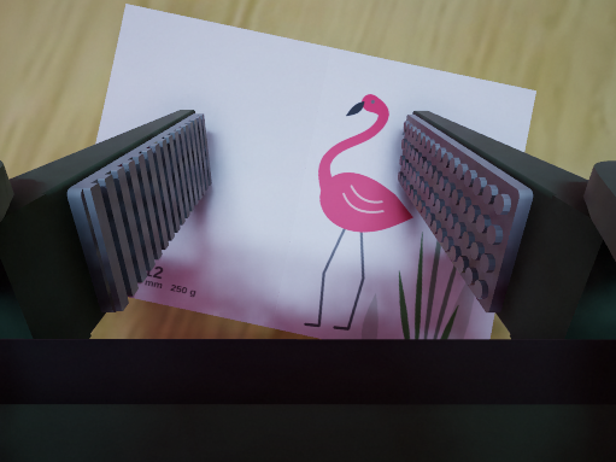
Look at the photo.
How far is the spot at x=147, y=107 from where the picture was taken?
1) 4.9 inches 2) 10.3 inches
1
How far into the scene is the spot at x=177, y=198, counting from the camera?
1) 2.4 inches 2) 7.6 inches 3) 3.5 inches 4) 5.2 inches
3
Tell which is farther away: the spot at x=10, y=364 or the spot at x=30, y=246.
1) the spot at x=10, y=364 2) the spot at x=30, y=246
2
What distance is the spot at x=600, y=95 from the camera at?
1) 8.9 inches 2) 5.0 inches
2
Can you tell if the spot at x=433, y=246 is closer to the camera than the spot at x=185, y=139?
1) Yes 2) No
2
